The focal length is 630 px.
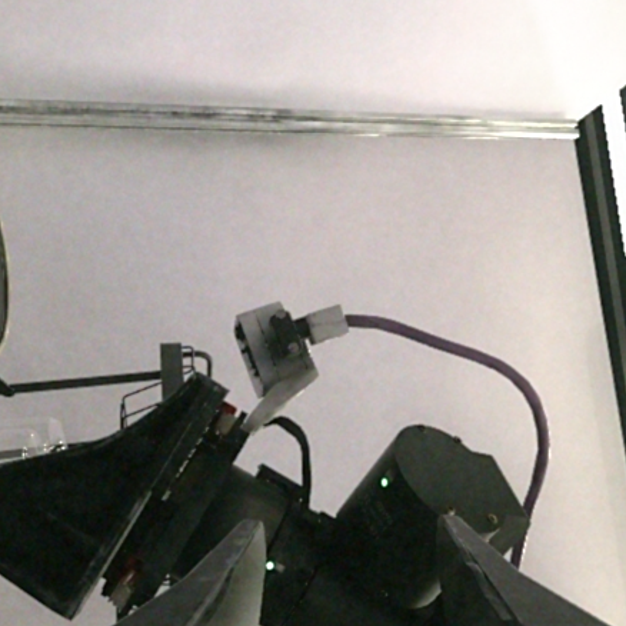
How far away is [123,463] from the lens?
0.874ft

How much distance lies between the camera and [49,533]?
255 mm

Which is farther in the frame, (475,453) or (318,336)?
(318,336)

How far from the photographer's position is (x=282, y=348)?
1.003ft

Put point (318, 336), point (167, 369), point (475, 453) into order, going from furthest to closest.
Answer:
point (167, 369), point (318, 336), point (475, 453)

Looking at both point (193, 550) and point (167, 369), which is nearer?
point (193, 550)

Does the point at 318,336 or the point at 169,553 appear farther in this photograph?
the point at 318,336

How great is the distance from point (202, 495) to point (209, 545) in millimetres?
23

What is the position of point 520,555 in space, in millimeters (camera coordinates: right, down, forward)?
(120, 140, 357)

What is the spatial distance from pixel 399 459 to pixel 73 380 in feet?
1.28

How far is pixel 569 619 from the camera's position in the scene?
80mm

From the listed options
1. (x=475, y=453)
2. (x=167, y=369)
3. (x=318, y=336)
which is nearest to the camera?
(x=475, y=453)

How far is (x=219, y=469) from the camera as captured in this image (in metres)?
0.28

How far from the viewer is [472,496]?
0.843 ft

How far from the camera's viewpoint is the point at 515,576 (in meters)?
0.10

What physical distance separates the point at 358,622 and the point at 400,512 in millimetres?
67

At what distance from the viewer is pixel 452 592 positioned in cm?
12.0

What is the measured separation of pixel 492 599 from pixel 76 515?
21.1 cm

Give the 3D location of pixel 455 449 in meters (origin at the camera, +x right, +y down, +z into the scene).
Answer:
(0.064, 0.061, 0.279)

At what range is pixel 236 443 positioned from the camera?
27.4 centimetres

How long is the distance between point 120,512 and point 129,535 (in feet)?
0.34

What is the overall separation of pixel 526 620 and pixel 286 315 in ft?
0.78

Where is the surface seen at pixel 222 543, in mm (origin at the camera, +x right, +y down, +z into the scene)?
(-17, 44, 122)
